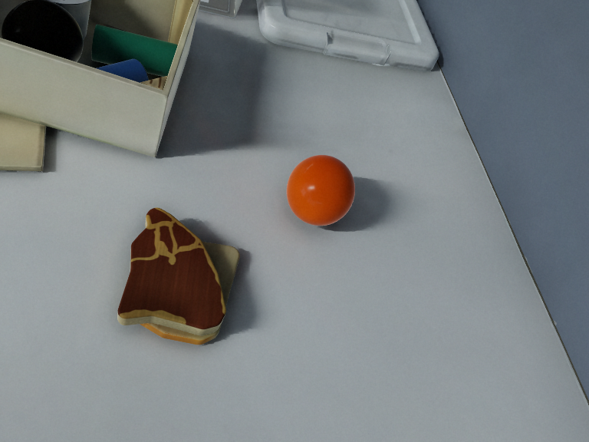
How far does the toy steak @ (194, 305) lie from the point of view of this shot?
The camera is 30.2 cm from the toy steak @ (194, 305).
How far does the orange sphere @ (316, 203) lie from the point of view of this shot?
The camera is 35.4 cm from the orange sphere @ (316, 203).
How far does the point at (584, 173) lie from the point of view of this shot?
The camera is 38.2 cm from the point at (584, 173).
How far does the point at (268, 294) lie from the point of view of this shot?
The camera is 34.4 cm from the point at (268, 294).
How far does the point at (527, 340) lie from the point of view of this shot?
The camera is 38.6 cm from the point at (527, 340).
